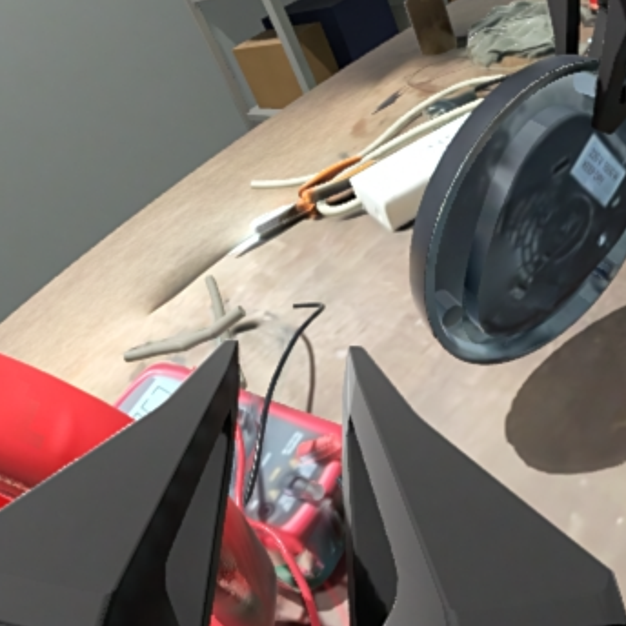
distance from the orange handled pliers at 315,190 to the spot at pixel 450,91?
A) 23.1 cm B) 9.8 cm C) 15.0 cm
Answer:
A
How far from the camera would you say the brown bottle at 434,30 is?
A) 150.7 cm B) 47.1 cm C) 69.4 cm D) 102.3 cm
Answer:
C
Would you say the orange handled pliers at 315,190 lies more than 20 cm from where the camera is?
A) No B) Yes
Answer:
B
Is the spot at pixel 454,592 or the spot at pixel 561,326 the nearer one?
A) the spot at pixel 561,326 B) the spot at pixel 454,592
Answer:
B
What's the distance between the brown bottle at 434,30 and the spot at pixel 272,588?
A) 72.7 cm B) 43.6 cm C) 121.4 cm
Answer:
A
Depth estimate for the spot at pixel 615,121, please.
A) 71.3 cm B) 38.3 cm C) 20.5 cm D) 11.0 cm
Answer:
C
Please compare the spot at pixel 401,539 and the spot at pixel 495,306 and say which is nearer to the camera.
A) the spot at pixel 495,306 B) the spot at pixel 401,539
Answer:
B
